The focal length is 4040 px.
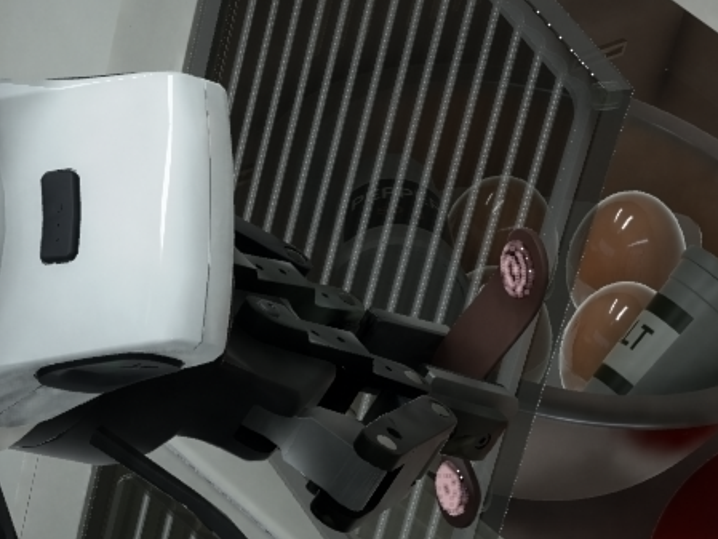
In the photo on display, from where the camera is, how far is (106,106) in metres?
0.894

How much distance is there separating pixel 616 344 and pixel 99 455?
0.321m

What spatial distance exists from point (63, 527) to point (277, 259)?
0.293 m

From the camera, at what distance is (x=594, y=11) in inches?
55.91

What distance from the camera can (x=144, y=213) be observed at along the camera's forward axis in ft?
2.898

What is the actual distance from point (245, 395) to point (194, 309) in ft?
0.311

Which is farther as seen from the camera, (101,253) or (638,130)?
(638,130)

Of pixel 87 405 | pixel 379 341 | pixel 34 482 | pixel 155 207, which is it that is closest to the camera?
pixel 155 207

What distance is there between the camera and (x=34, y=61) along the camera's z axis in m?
1.890

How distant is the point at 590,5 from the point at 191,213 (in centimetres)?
55.6

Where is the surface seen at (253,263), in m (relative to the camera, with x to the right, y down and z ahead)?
(-0.027, -0.002, 1.028)

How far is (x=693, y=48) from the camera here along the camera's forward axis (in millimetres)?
1461

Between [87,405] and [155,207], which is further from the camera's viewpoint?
[87,405]

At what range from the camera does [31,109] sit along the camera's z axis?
902 mm

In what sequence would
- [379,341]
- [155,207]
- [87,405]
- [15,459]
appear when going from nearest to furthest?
[155,207], [87,405], [379,341], [15,459]

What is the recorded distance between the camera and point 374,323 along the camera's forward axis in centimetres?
106.1

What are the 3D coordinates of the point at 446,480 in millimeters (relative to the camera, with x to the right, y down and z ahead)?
(24, 58, 1106)

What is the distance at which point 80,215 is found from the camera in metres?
0.891

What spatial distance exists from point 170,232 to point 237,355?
0.327 feet

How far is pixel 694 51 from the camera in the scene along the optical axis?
146.1 centimetres

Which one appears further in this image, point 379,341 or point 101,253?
point 379,341

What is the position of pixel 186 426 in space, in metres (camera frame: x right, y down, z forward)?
(-0.041, 0.038, 0.967)

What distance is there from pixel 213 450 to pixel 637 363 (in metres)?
0.135
